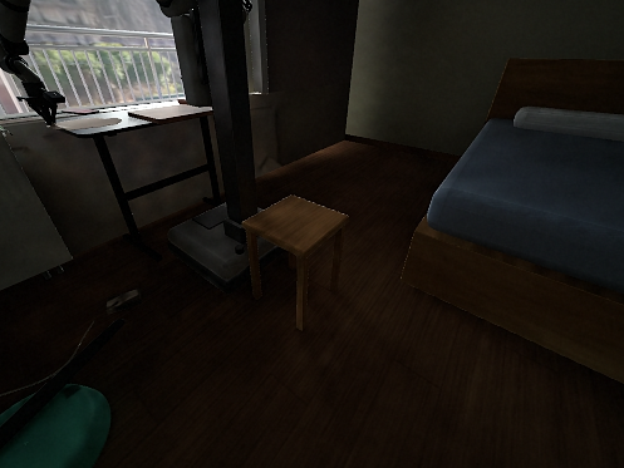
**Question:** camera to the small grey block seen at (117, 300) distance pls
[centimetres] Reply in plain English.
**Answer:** 111.5 centimetres, roughly.

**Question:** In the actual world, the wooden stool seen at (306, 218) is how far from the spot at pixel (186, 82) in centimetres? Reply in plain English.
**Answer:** 67.4 centimetres or so.

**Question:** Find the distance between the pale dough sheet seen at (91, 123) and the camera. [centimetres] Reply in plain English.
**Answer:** I'd estimate 99.4 centimetres.

